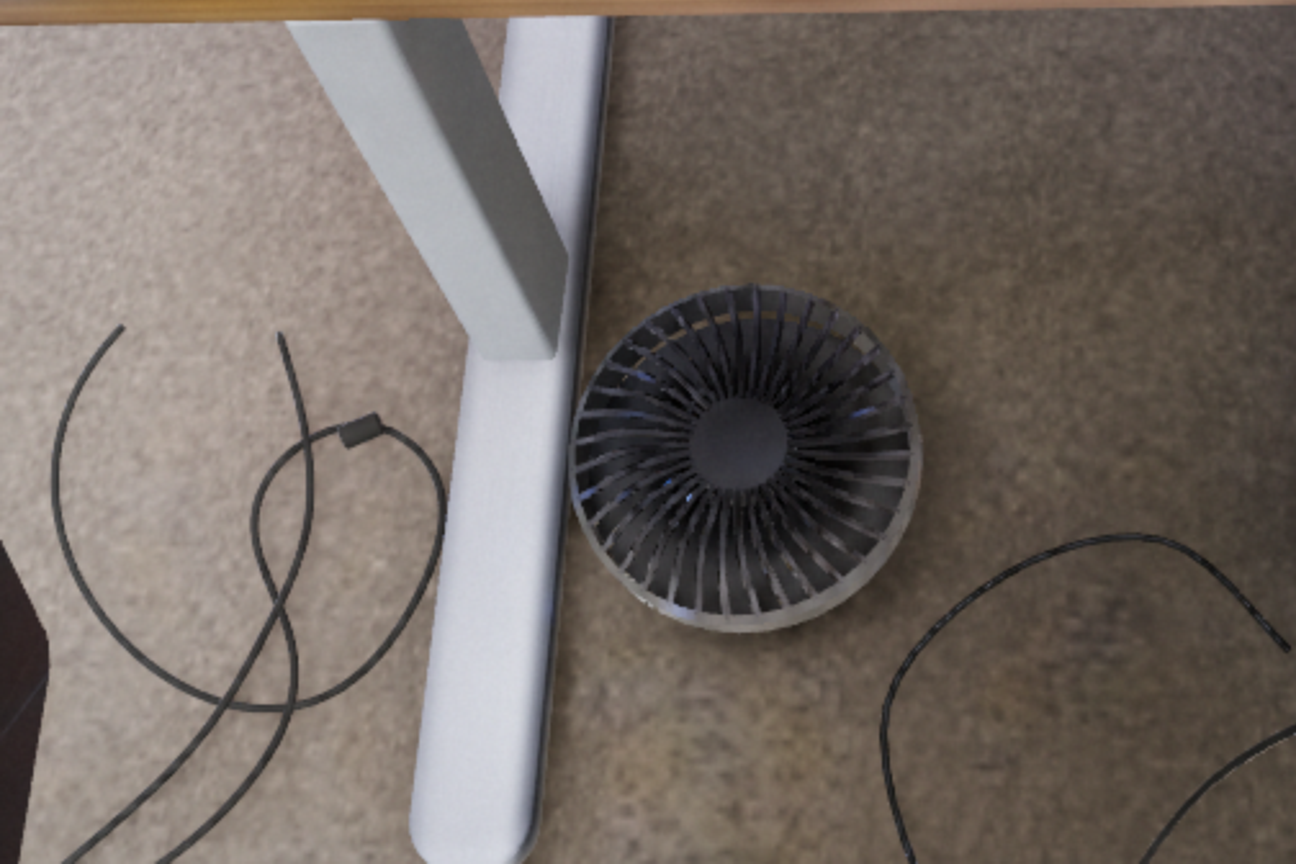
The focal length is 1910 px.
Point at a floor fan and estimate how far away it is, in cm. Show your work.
Position in the image: (790, 438)
Endpoints: (621, 583), (872, 332)
Span in pixels = sqrt((872 - 621)**2 + (583 - 332)**2) = 355 px
Physical span ~ 20.9 cm
Depth = focal length * physical span / span in pixels = 1910 * 20.9 / 355 = 112.4 cm
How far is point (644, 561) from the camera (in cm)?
111.3
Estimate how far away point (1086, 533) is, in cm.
114.9
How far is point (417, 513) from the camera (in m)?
1.205
